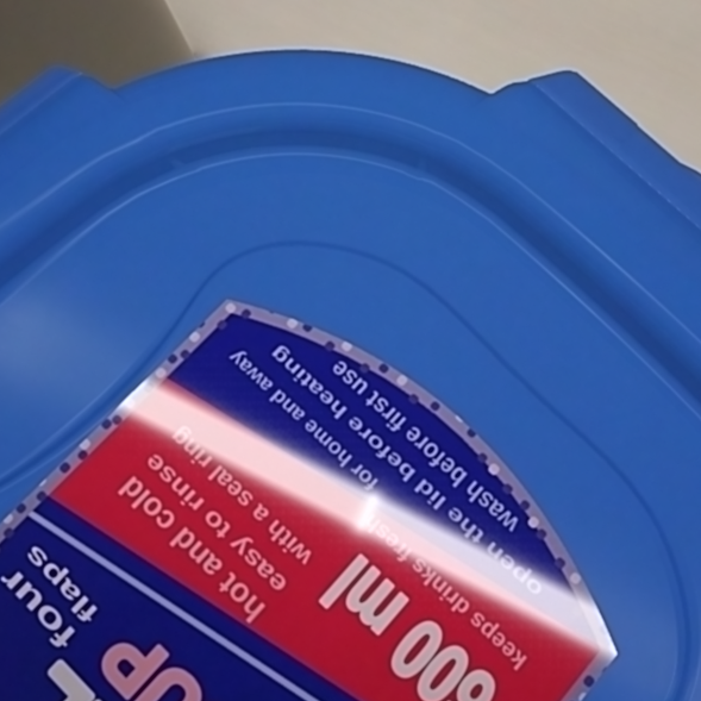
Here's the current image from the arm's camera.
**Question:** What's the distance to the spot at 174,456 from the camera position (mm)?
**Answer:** 73 millimeters

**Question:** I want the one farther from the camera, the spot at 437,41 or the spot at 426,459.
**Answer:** the spot at 437,41

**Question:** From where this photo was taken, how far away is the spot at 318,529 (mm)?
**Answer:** 71 millimeters

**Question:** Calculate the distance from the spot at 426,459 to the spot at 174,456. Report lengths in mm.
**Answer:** 18 millimeters

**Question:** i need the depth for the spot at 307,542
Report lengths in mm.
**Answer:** 71 millimeters

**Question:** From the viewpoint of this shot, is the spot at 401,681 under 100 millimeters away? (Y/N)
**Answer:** Y

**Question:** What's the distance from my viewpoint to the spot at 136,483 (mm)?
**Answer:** 73 millimeters

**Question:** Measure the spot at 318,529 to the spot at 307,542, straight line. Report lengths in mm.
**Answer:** 1 millimeter

